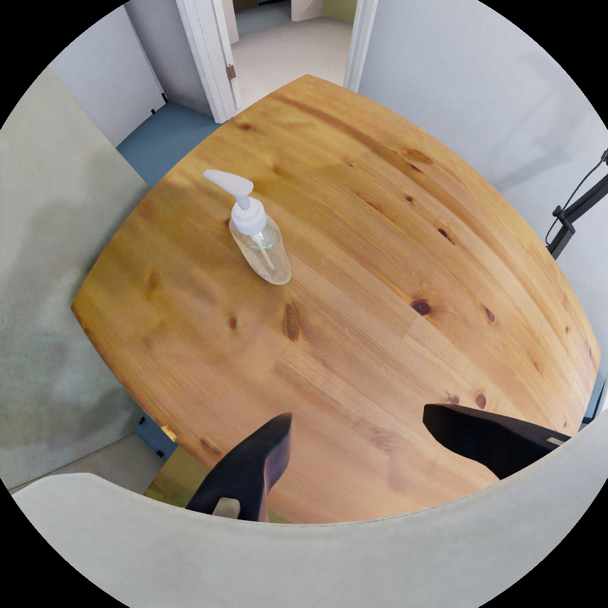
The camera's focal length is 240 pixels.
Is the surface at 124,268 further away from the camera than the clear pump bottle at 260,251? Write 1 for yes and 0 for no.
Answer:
1
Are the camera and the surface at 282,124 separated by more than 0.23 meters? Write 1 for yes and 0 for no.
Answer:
1
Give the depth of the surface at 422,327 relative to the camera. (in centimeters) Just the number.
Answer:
31.8
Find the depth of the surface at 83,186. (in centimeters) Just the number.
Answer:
23.5
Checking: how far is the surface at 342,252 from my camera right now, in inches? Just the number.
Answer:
13.0
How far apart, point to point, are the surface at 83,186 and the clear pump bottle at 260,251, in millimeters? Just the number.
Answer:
341
